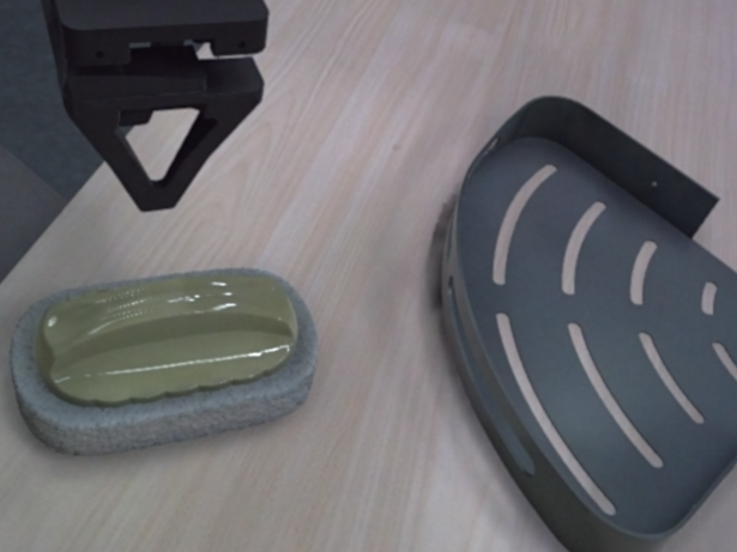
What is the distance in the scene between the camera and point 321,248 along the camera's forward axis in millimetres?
473

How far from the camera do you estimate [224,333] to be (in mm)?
377

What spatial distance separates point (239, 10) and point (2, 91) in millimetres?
1354

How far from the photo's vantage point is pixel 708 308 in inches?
19.47

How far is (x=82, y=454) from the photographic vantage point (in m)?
0.36

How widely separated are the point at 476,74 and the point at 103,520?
40.3cm

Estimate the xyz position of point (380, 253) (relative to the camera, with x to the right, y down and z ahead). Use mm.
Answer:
(7, -13, 478)

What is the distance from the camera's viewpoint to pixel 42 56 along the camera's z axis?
5.102 feet

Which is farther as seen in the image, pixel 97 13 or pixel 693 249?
pixel 693 249

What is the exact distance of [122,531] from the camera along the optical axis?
0.35 meters

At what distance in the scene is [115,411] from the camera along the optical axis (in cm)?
35.8

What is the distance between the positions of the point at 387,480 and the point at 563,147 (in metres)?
0.28

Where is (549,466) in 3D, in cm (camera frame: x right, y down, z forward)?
(7.6, 8.0, 36.6)

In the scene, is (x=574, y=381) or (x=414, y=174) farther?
(x=414, y=174)

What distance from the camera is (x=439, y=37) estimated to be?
639mm

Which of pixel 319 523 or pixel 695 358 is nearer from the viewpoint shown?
pixel 319 523

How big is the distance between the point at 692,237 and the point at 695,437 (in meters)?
0.15

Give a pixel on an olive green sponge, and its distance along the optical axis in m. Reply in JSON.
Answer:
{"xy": [223, 356], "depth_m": 0.377}
